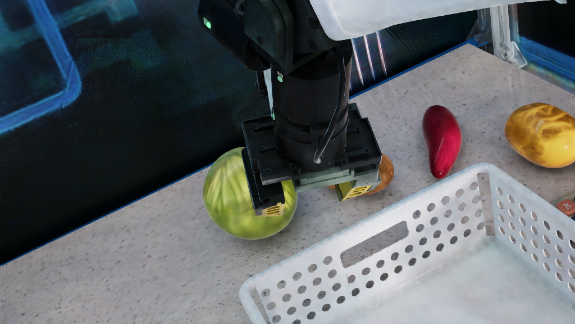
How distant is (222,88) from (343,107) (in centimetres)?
38.4

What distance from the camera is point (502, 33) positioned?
3.270ft

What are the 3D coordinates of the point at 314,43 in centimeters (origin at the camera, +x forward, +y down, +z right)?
(42.3, -7.0, 1.6)

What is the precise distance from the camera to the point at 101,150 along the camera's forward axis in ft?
2.773

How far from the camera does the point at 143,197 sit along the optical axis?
88.6cm

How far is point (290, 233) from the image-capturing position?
75.5 centimetres

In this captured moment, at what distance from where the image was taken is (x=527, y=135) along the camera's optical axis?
71.3 centimetres

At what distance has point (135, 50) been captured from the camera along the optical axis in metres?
0.809

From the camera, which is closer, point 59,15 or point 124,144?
point 59,15

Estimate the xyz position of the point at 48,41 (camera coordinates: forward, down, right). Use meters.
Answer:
(0.764, -0.129, -0.256)

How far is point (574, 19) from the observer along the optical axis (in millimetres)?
255

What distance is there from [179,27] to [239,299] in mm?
324

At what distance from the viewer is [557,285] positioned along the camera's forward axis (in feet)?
1.946

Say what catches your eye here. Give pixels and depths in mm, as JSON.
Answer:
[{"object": "white plastic basket", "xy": [497, 293], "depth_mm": 616}, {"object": "golden yellow produce", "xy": [528, 134], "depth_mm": 712}, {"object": "dark red vegetable", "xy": [446, 131], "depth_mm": 770}]

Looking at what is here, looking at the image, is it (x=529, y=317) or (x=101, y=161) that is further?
(x=101, y=161)

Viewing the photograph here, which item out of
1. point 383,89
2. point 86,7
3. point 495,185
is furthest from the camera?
point 383,89

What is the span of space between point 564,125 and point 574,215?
99 millimetres

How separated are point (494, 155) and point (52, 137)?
0.494m
